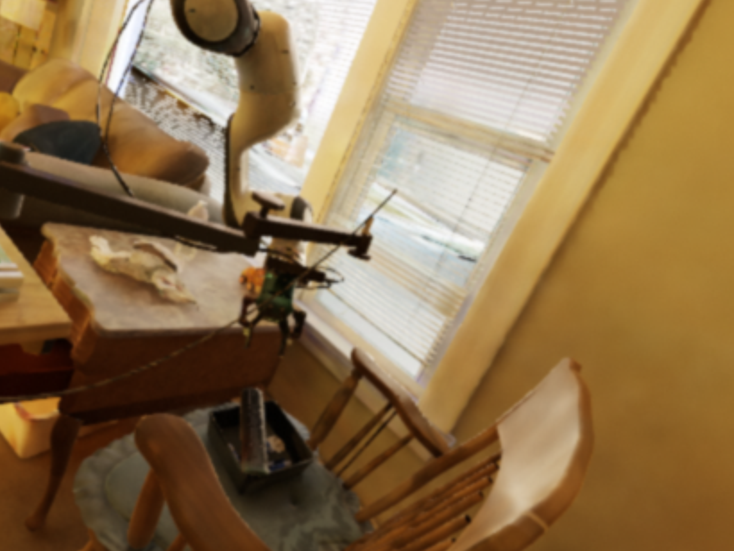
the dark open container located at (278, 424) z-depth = 36.4 in.
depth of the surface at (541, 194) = 41.3 in.
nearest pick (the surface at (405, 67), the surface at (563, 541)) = The surface at (563, 541).
